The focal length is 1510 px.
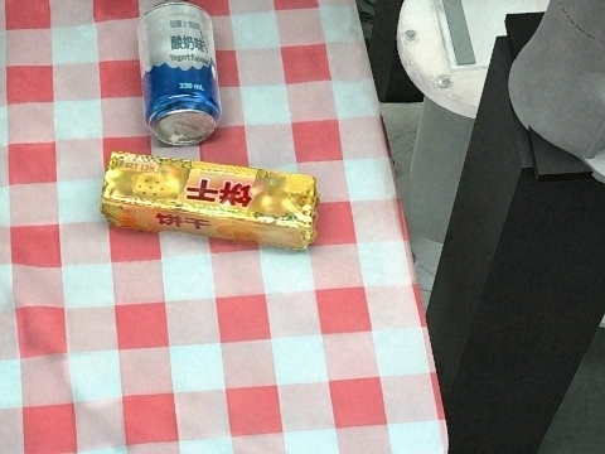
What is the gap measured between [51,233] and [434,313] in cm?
67.4

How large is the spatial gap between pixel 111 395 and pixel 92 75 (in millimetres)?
309

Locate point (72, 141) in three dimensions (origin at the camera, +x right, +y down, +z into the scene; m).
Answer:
(-0.197, -0.073, 1.289)

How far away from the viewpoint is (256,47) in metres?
1.34

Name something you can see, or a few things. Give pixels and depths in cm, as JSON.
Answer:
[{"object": "yellow snack package", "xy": [160, 201], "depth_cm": 121.4}]

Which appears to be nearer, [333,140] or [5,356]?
[5,356]

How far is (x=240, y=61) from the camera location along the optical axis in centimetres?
133.4

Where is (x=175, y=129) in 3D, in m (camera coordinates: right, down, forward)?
(-0.108, -0.083, 1.282)

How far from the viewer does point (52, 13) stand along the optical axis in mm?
1359

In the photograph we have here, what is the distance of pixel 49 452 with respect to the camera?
1.16 m

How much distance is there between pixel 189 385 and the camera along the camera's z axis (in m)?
1.18

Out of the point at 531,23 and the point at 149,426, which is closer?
the point at 149,426

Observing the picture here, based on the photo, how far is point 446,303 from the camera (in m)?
1.72

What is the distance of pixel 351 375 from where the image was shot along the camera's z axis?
3.915 ft

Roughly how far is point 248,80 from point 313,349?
26.4 centimetres

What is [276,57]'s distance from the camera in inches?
52.79

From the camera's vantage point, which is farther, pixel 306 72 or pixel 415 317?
pixel 306 72

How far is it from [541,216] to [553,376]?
1.271ft
